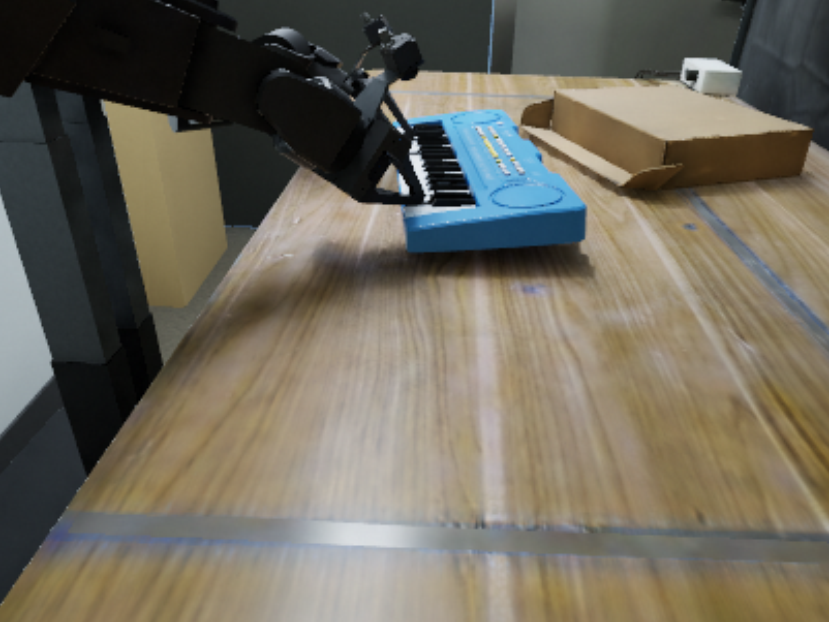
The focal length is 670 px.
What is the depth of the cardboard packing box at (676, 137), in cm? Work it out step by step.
Actual size ≈ 34.5 cm
Endpoints: (537, 137), (812, 137)
Apparent size = 812 - 537 = 275 px
Distance from the camera = focal length * actual size / apparent size = 670 * 34.5 / 275 = 84.1 cm
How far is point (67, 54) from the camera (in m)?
0.376
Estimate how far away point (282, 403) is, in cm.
41.9
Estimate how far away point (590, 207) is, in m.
0.736
